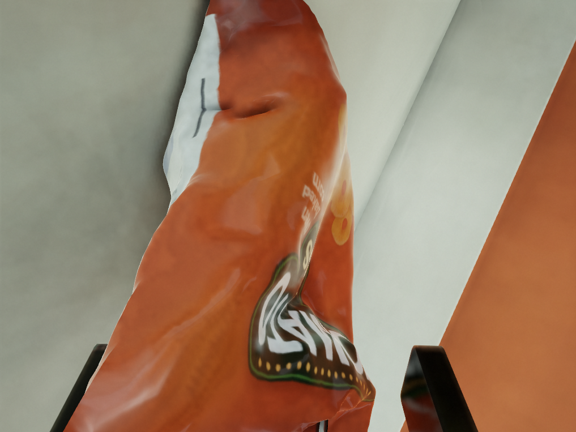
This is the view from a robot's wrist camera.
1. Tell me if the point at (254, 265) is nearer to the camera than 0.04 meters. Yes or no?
No
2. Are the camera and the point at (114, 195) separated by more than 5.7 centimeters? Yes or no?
Yes
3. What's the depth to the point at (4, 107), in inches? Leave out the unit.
3.0
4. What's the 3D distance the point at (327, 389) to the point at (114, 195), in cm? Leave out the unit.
7.6
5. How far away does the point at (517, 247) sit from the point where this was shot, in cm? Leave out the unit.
33.3
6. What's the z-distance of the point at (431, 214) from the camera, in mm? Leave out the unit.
346
